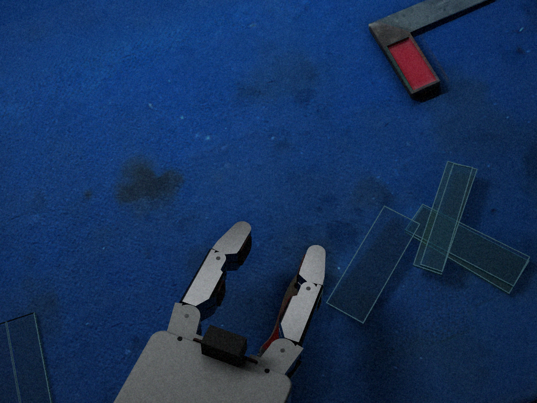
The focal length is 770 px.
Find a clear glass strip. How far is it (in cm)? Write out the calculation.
Pixel: (26, 361)
Endpoints: (13, 363), (43, 357)
Apparent size = √((43 - 13)² + (363 - 357)²) = 31 px
True size ≈ 3.7 cm
Depth = focal length · true size / apparent size = 770 · 3.7 / 31 = 91.9 cm
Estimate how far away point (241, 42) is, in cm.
107.8
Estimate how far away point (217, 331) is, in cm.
76.7
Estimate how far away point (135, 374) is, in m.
0.76
